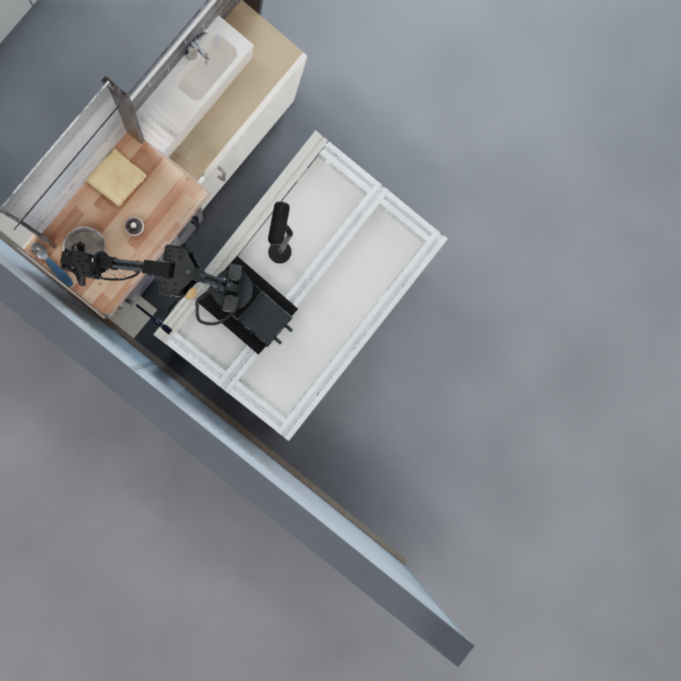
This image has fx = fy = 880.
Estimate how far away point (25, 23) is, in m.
2.65
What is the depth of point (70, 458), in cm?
265.1
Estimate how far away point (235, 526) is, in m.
2.70
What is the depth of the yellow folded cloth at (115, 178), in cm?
210.8
